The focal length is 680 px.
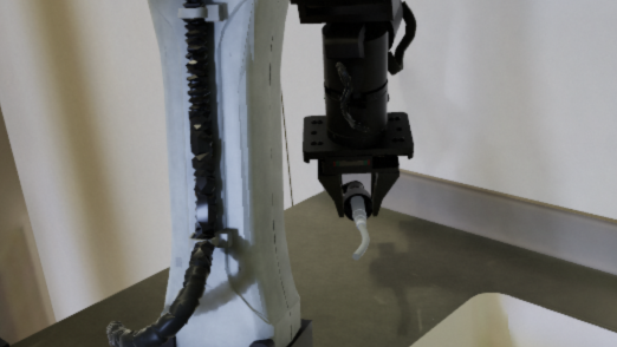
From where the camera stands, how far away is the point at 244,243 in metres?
0.32

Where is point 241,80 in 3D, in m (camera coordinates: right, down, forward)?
(-0.030, -0.042, 0.310)

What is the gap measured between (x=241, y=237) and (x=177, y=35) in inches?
3.85

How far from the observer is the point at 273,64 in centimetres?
33.5

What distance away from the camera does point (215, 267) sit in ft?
1.07

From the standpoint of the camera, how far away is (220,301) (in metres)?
0.33

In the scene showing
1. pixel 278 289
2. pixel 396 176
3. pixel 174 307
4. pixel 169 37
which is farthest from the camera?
pixel 396 176

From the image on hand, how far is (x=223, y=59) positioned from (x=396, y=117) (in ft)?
1.23

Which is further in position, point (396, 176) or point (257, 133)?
point (396, 176)

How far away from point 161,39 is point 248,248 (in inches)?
4.17

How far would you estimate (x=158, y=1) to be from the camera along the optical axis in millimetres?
312

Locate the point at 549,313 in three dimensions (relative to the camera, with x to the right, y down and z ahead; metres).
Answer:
(0.222, 0.129, 0.632)

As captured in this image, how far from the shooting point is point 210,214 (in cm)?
31.2

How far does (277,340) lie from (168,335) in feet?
0.22

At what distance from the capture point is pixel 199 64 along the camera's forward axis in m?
0.30

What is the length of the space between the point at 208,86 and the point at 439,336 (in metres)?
0.40

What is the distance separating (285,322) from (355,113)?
29.2 cm

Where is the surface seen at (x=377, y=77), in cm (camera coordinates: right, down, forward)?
(6.0, -8.3, 59.2)

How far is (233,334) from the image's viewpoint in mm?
328

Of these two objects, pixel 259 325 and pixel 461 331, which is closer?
pixel 259 325

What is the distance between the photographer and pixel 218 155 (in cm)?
31.5

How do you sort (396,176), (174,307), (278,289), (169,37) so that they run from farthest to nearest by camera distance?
1. (396,176)
2. (278,289)
3. (169,37)
4. (174,307)
